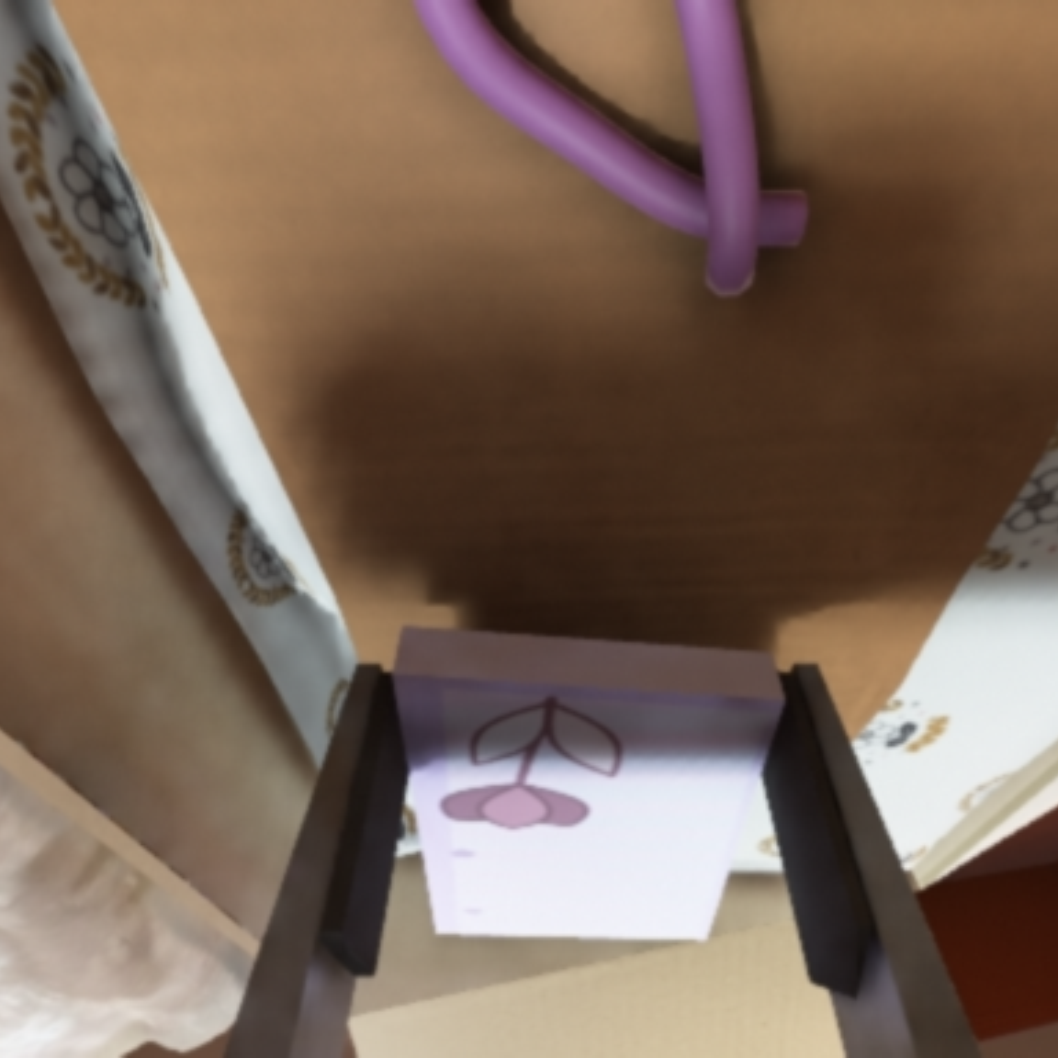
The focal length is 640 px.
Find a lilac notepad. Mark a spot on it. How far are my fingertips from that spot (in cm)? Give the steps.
Where the fingertips would meet: pixel (585, 703), depth ~ 12.0 cm
Lilac notepad: pixel (585, 825), depth ~ 14.1 cm
Forward = object depth - fingertip depth = 14.1 - 12.0 = 2.1 cm
Right of the fingertips ~ 0.1 cm
Down from the fingertips ~ 3.3 cm
Total distance = sqrt(forward**2 + right**2 + down**2) = sqrt(2.1**2 + 0.1**2 + 3.3**2) = 3.9 cm
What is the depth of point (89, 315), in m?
0.105
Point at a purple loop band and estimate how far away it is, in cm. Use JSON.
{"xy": [770, 219], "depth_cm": 7.8}
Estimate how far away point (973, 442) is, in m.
0.110
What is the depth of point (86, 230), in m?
0.101
